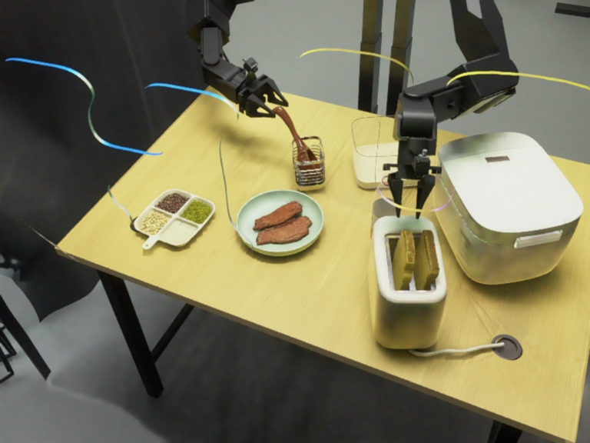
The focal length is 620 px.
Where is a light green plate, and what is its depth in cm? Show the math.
Pixel: (260, 208)
Edges: (236, 223), (323, 223)
Apparent size = 323 - 236 = 87 px
Actual size ≈ 20.8 cm
Distance = focal length × actual size / apparent size = 620 × 20.8 / 87 = 148.2 cm
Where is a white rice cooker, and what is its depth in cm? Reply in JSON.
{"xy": [522, 216], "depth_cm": 123.3}
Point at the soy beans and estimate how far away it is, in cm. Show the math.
Pixel: (150, 224)
Edges: (144, 232), (161, 214)
Apparent size = √((161 - 144)² + (232 - 214)²) = 25 px
Actual size ≈ 6.4 cm
Distance = focal length × actual size / apparent size = 620 × 6.4 / 25 = 158.7 cm
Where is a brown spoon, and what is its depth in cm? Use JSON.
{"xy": [306, 152], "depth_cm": 155.1}
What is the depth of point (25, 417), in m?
1.983
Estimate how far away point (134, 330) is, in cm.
174.6
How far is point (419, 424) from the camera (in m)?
1.917
